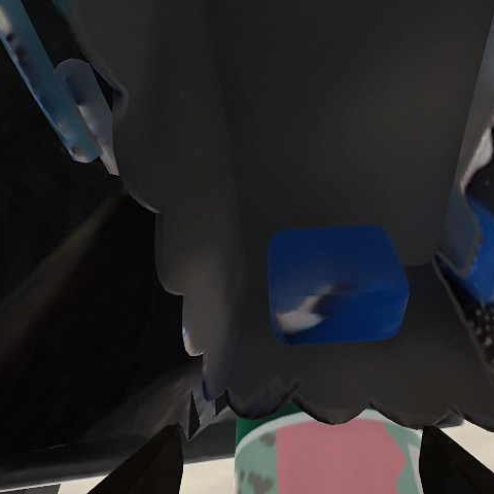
Question: Figure out whether point (469, 270) lies left or right of the hand. Use a full sentence.
Answer: In the photo, point (469, 270) is found to the right of the gripper.

Question: Figure out whether point (478, 374) lies left or right of the hand. Use a full sentence.
Answer: In the photo, point (478, 374) is found to the right of the gripper.

Question: The blue soap bar at (309, 283): how far in front of the fingers, along the direction the hand points? Use a full sentence.
Answer: Along the tool axis, the blue soap bar at (309, 283) sits beyond the tool tip by 5.1 cm.

